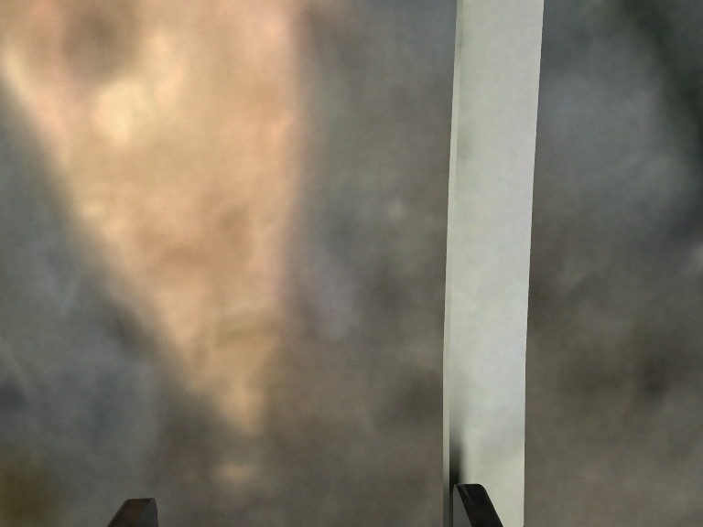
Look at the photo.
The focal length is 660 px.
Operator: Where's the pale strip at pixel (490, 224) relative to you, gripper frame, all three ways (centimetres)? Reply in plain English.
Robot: To get to the pale strip at pixel (490, 224): 5.8 cm right, 6.6 cm up and 7.1 cm forward.
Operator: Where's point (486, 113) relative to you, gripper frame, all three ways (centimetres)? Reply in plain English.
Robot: To get to point (486, 113): 5.6 cm right, 10.3 cm up and 7.0 cm forward.
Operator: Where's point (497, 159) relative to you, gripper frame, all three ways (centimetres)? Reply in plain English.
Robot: To get to point (497, 159): 6.0 cm right, 8.8 cm up and 7.1 cm forward.
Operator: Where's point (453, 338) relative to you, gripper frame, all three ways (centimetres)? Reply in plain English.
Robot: To get to point (453, 338): 4.6 cm right, 2.8 cm up and 6.8 cm forward.
